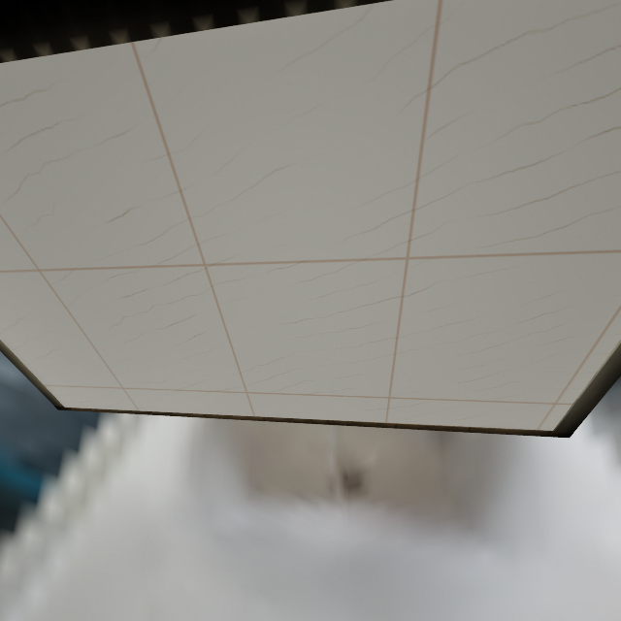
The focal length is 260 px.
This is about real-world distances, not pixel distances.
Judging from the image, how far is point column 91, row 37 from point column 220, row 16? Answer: around 15.5 inches
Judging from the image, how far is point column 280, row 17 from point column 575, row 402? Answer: around 78.9 inches
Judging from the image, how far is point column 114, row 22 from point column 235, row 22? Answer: around 13.7 inches
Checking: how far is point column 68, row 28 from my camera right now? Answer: around 29.9 inches
